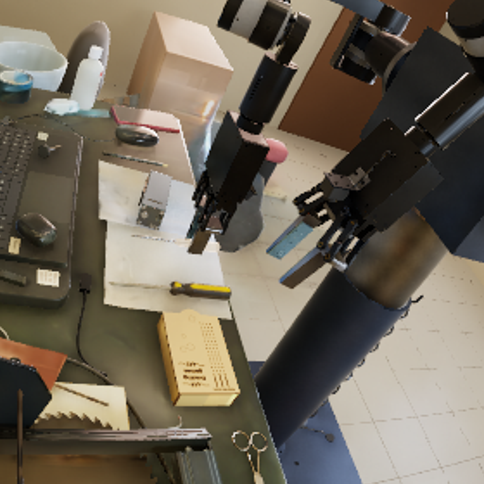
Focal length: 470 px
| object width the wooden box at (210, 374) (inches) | 3.5 |
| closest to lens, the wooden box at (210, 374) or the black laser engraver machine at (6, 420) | black laser engraver machine |
